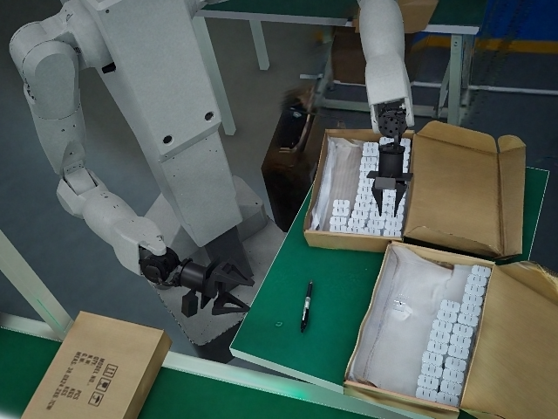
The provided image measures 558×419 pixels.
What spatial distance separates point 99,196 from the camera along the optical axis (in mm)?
1549

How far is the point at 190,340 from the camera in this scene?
6.888ft

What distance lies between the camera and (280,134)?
96.34 inches

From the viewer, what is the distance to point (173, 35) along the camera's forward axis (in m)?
1.367

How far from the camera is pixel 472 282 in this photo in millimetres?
1441

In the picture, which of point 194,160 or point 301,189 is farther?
point 301,189

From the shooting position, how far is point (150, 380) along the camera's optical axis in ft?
4.974

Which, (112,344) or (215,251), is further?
(215,251)

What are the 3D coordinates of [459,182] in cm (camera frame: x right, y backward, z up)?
(47.5, -165.7, 7.2)

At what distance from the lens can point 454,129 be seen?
1.716m

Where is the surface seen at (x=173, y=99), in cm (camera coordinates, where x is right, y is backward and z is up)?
(-24.6, -147.1, 25.6)

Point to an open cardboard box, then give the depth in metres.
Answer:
[493, 188], 1.653 metres

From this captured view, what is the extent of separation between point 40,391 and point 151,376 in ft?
0.861

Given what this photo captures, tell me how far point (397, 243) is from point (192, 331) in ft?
2.928

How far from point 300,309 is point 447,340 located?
0.355m

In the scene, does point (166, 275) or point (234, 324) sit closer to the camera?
point (166, 275)

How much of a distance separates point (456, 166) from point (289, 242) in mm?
494

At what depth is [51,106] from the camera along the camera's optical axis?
1.409 meters

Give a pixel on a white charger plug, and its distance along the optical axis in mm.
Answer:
[458, 362], 1326 mm
